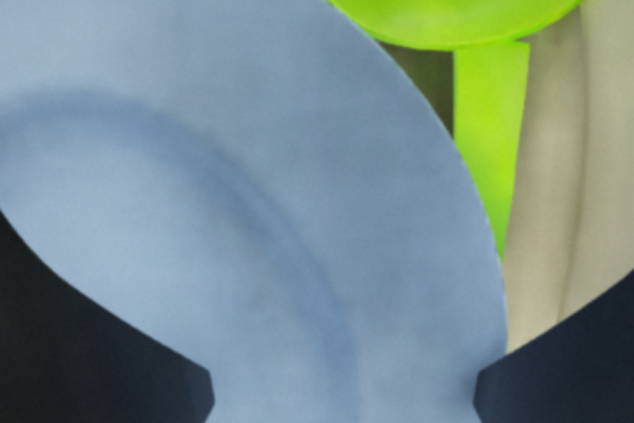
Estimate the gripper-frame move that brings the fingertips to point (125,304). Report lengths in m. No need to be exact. left 0.07, then up 0.02, then forward 0.02
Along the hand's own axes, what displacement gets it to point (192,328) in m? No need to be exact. left 0.05, then up 0.01, then forward 0.02
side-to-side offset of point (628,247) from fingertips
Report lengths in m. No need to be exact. right 0.09
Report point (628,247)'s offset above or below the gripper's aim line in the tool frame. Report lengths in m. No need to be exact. up 0.04
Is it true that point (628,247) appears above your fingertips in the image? yes
